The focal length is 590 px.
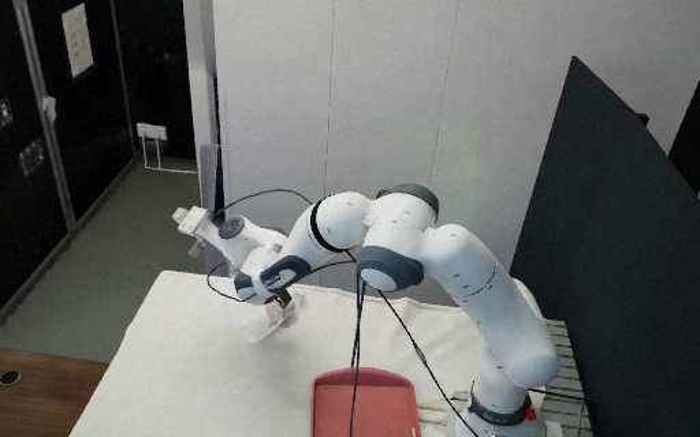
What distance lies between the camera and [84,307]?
271.9 cm

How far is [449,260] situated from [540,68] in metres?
1.185

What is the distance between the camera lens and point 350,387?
1503mm

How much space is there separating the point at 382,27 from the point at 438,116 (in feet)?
1.203

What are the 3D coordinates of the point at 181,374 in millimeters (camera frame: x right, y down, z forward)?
(-426, 395, 1500)

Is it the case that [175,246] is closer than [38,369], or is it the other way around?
[38,369]

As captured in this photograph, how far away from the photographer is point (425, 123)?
6.920ft

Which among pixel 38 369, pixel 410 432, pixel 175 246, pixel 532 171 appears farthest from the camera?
pixel 175 246

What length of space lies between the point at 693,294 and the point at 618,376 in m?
0.368

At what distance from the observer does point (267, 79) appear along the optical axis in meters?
2.079

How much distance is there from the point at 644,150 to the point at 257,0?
125.2 cm

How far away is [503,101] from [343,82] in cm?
55.3

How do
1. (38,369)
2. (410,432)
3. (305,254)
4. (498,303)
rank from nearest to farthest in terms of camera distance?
(498,303) < (305,254) < (410,432) < (38,369)

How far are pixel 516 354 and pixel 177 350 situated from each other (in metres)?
0.902

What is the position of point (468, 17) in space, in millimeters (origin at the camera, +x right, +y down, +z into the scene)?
(377, -642, 1893)

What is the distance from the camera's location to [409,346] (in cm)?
163.4

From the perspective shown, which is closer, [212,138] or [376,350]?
[376,350]

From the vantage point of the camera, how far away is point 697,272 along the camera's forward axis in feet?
3.710

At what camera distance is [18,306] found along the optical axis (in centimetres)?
269.5

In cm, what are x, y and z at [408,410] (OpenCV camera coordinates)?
(14.2, 47.1, 145.7)

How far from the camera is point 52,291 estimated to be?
279.2cm

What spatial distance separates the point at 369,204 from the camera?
1108 mm

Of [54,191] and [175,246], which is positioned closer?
[54,191]
